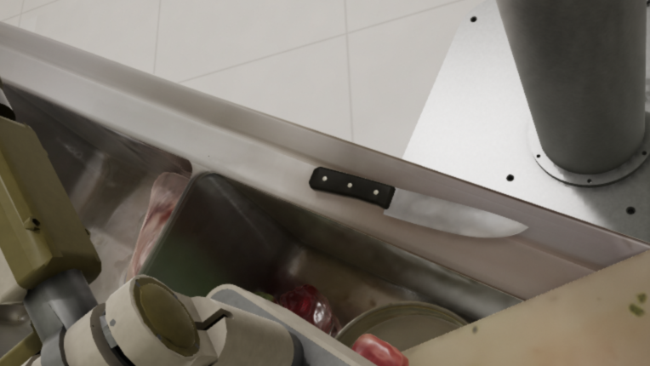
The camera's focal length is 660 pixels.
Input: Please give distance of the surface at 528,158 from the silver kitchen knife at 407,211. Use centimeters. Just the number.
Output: 48
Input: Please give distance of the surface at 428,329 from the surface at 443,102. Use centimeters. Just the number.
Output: 49
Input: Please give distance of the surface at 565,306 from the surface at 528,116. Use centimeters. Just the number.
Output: 60
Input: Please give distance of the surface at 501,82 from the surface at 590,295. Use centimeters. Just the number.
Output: 65
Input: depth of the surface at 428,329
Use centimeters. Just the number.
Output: 82
